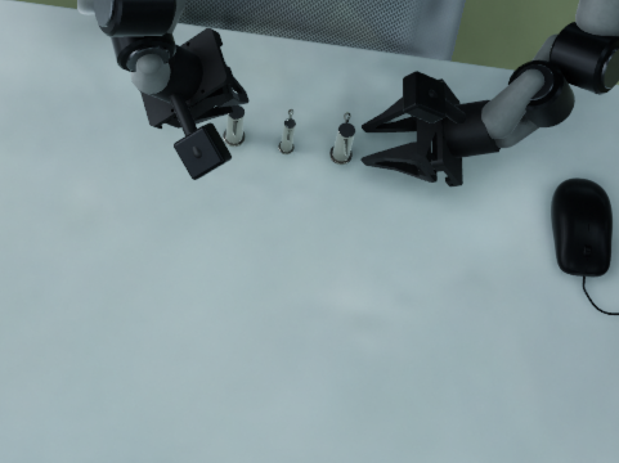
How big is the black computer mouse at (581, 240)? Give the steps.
Physical size: about 10.8 cm
Endpoints: (581, 179), (581, 276)
Apparent size = 276 - 179 = 97 px
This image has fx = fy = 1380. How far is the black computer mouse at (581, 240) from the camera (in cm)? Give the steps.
Distance from the camera = focal length * physical size / apparent size = 1380 * 10.8 / 97 = 153.6 cm
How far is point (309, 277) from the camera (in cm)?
148.5
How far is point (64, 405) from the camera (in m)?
1.424
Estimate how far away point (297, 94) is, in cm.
159.3
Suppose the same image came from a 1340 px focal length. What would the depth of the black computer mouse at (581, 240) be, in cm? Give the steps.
Distance from the camera = focal length * physical size / apparent size = 1340 * 10.8 / 97 = 149.2 cm
